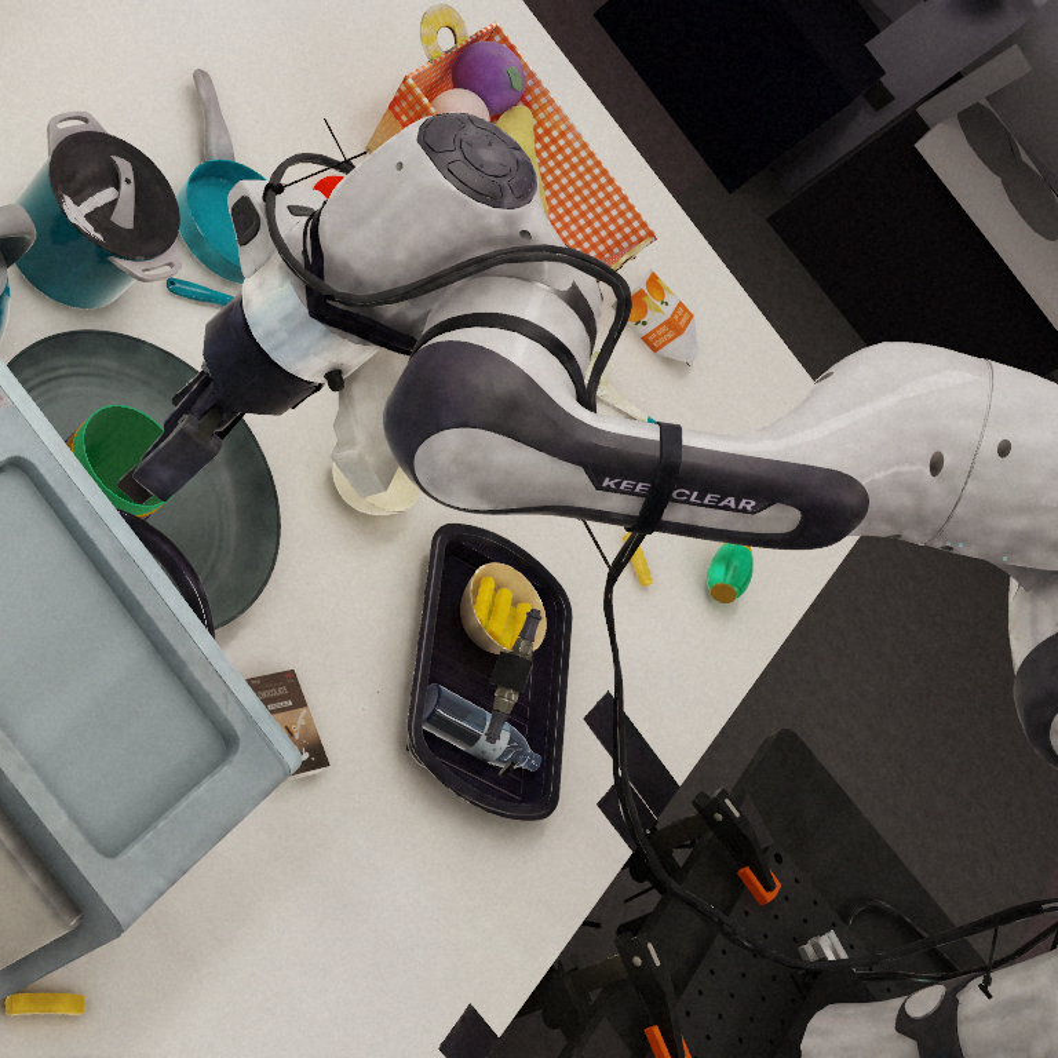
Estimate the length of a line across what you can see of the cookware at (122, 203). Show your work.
Physical size ≈ 11.3 cm
Opposite edges: (60, 141), (168, 249)
Size in pixels = sqrt((168 - 60)^2 + (249 - 141)^2) = 153 px
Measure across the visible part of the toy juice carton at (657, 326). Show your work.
Physical size ≈ 5.5 cm
Opposite edges: (643, 340), (683, 303)
Size in pixels = sqrt((683 - 643)^2 + (340 - 303)^2) = 54 px
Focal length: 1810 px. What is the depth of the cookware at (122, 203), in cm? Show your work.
Distance = focal length * physical size / size in pixels = 1810 * 11.3 / 153 = 133.7 cm
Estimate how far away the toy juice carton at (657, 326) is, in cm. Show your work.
Distance = focal length * physical size / size in pixels = 1810 * 5.5 / 54 = 184.4 cm
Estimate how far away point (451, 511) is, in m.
1.57
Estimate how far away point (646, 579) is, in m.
1.68
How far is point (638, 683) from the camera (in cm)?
162.3
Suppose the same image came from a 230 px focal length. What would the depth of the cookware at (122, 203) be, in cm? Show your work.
Distance = focal length * physical size / size in pixels = 230 * 11.3 / 153 = 17.0 cm
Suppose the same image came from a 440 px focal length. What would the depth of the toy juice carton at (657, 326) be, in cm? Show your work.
Distance = focal length * physical size / size in pixels = 440 * 5.5 / 54 = 44.8 cm
